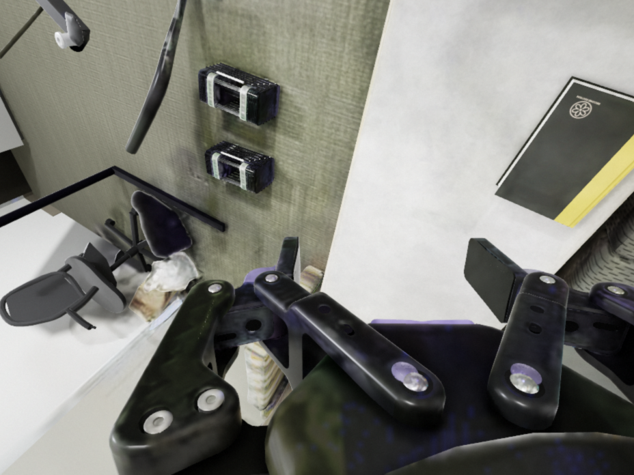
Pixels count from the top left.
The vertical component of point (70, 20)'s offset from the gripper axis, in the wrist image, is one hundred fifty-three millimetres up.
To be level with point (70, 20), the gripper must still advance two hundred fifty-seven millimetres.
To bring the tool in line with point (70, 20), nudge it left.
